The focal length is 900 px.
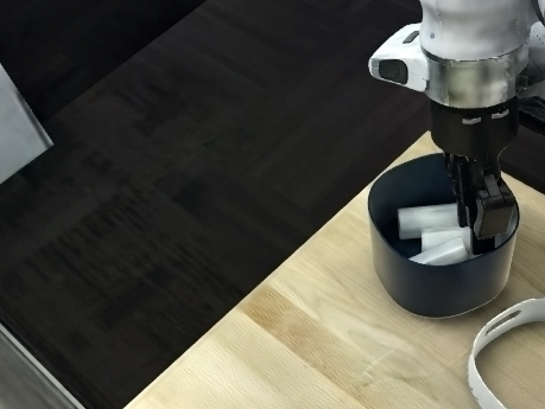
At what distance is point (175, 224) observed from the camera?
6.995 ft

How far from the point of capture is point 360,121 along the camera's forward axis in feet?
7.472

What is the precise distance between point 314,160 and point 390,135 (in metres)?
0.200

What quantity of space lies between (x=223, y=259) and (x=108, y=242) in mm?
289

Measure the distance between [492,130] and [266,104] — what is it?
1614mm

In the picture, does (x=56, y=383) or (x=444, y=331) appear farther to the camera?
(x=56, y=383)

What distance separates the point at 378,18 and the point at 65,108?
89.9 centimetres

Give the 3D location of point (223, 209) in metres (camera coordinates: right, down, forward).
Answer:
(-0.117, 0.011, 2.145)

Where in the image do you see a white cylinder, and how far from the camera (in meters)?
[411,218], 0.938 meters

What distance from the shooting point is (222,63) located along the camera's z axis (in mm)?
2477

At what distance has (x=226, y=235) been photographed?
2094 mm

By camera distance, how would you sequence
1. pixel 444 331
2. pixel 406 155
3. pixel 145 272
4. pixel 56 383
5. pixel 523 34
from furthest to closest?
pixel 145 272, pixel 56 383, pixel 406 155, pixel 444 331, pixel 523 34

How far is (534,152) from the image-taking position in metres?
2.149

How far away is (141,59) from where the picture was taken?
8.289 feet

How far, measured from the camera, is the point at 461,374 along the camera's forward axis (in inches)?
33.87

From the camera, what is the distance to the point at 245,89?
2.401m

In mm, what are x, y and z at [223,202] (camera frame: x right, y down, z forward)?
(-117, -6, 2160)

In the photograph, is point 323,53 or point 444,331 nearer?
point 444,331
